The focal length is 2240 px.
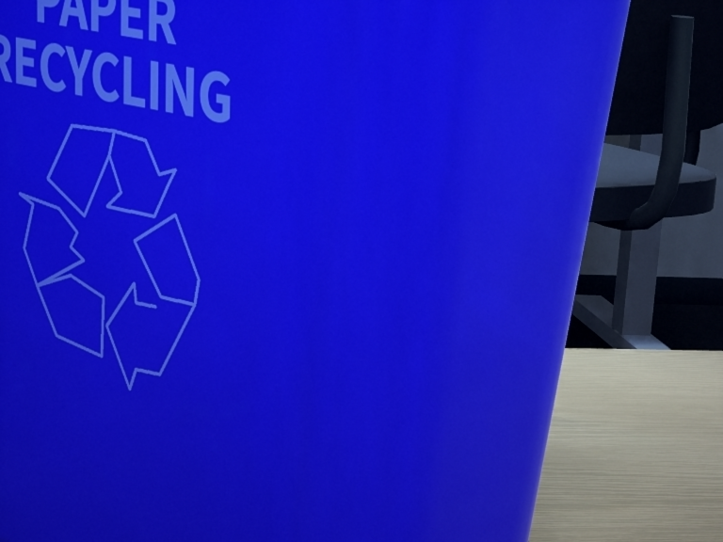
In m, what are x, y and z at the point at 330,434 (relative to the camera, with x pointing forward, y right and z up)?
(0.815, -0.011, -0.059)

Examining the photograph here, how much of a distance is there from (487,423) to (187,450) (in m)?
0.12

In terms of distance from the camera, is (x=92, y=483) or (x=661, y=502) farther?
(x=661, y=502)

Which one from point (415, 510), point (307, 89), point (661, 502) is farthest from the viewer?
point (661, 502)

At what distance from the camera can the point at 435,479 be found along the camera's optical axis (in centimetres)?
83.8

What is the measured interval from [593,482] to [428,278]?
314mm

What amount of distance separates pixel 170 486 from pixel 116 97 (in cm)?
15.0

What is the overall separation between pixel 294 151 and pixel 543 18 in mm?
106

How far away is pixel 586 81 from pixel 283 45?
0.434 ft

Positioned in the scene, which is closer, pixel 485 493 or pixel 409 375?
pixel 409 375

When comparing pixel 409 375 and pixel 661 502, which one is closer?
pixel 409 375

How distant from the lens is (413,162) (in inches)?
30.97

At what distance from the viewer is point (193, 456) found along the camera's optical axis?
848 millimetres

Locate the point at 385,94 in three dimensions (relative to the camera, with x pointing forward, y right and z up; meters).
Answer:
(0.777, 0.008, 0.061)

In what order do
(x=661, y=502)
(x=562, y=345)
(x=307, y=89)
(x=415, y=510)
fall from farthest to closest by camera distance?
1. (x=661, y=502)
2. (x=562, y=345)
3. (x=415, y=510)
4. (x=307, y=89)

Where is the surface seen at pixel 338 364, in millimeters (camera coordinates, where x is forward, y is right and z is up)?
(806, -8, -34)

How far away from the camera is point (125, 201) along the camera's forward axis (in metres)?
0.84

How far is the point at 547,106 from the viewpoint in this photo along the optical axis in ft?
2.73

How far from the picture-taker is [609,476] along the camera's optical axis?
3.609 feet

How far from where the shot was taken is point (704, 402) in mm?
1252

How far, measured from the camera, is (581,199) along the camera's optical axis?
0.87 metres

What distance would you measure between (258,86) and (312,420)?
12.3 cm

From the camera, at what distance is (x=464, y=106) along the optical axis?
791 millimetres
